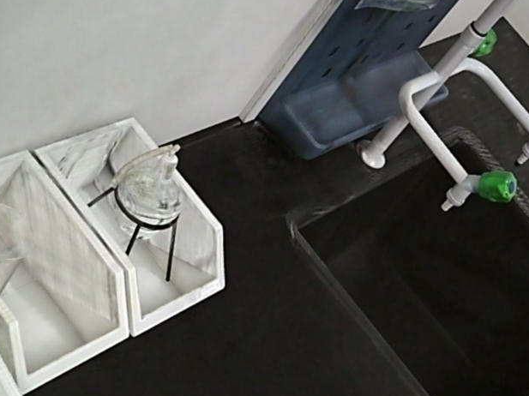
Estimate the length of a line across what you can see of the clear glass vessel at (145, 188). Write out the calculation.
Actual size ≈ 7.7 cm
Edges: (143, 153), (148, 223)
Size in pixels = √((148 − 143)² + (223 − 153)²) = 70 px
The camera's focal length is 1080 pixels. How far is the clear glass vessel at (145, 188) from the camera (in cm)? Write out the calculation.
Distance from the camera = focal length × actual size ÷ size in pixels = 1080 × 7.7 ÷ 70 = 118.8 cm
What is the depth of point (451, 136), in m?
1.901
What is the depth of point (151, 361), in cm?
126.8
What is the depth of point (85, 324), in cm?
121.3
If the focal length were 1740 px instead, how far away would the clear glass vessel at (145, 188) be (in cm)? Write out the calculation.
Distance from the camera = focal length × actual size ÷ size in pixels = 1740 × 7.7 ÷ 70 = 191.4 cm
